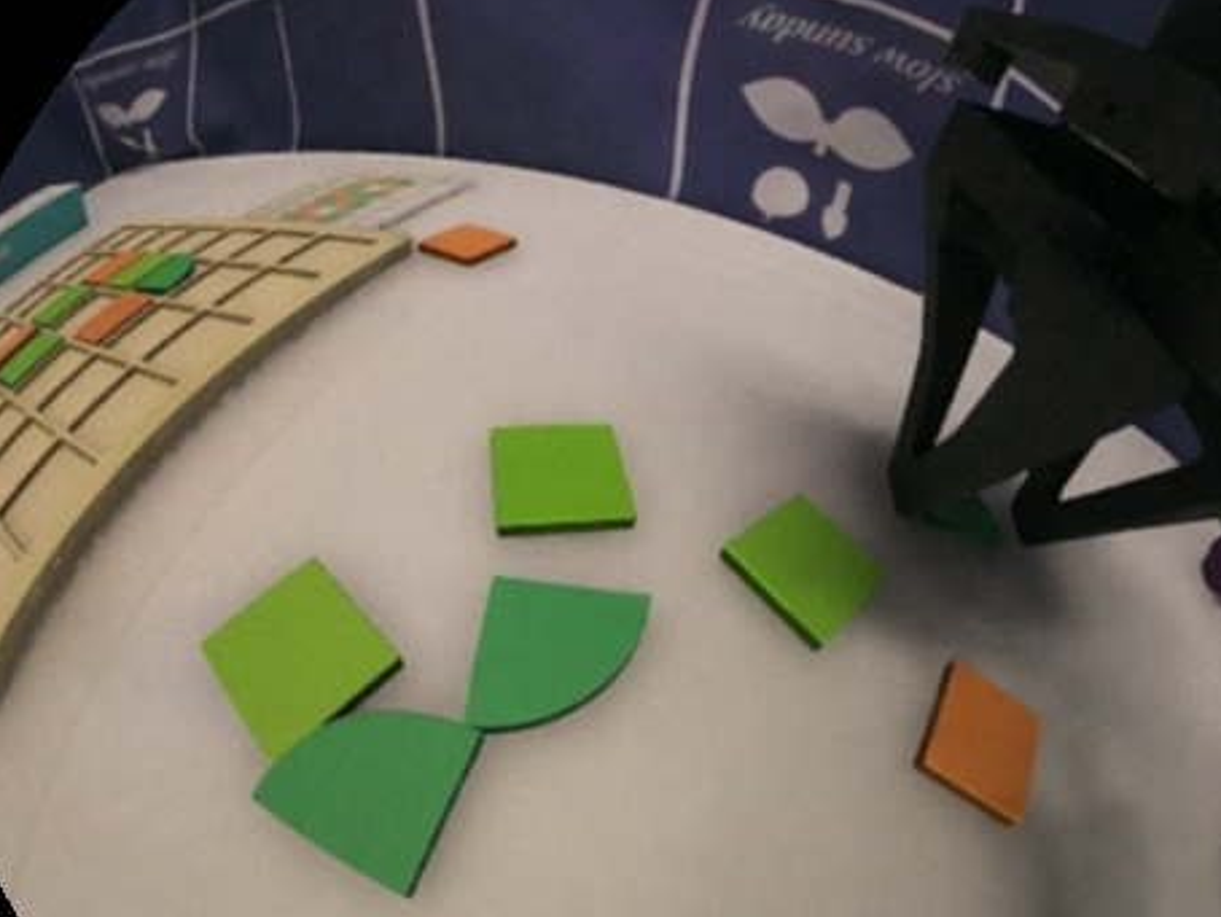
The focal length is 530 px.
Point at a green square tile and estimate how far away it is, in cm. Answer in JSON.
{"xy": [778, 552], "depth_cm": 9.9}
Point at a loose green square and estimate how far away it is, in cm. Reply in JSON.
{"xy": [528, 474], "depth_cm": 9.6}
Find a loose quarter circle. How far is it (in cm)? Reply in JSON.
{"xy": [582, 627], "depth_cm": 7.9}
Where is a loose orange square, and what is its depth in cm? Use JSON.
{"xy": [958, 746], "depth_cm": 8.1}
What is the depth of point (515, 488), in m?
0.093
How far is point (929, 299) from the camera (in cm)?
9.4
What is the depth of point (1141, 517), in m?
0.086
